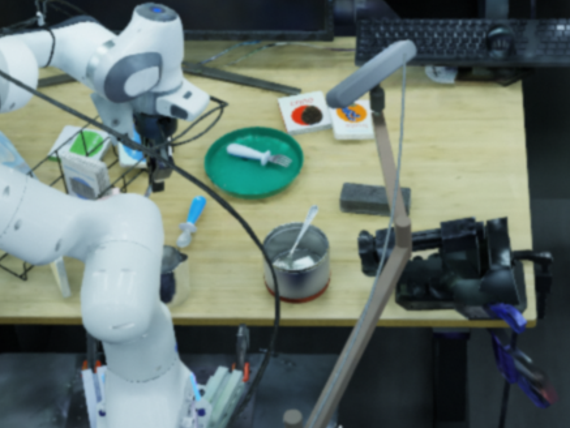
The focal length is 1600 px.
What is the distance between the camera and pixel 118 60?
251.6 cm

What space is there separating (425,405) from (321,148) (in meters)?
0.778

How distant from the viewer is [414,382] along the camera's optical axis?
11.667ft

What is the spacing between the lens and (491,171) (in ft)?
9.629

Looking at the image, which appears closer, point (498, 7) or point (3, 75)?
point (3, 75)

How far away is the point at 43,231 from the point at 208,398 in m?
0.504

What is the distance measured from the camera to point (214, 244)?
9.333 feet

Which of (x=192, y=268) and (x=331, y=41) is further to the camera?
(x=331, y=41)

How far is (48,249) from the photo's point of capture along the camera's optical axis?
2230 millimetres

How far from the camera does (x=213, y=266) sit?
280.6cm

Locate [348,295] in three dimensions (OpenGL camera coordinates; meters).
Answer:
(0.110, -0.140, -2.738)

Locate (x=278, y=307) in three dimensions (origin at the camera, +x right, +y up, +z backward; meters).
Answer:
(-0.010, -0.138, -2.371)

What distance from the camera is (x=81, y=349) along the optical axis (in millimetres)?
3688

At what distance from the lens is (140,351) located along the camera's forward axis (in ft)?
7.771

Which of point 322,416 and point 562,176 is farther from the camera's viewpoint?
point 562,176

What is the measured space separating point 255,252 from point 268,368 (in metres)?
0.233

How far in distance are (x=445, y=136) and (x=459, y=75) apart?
16.8 cm
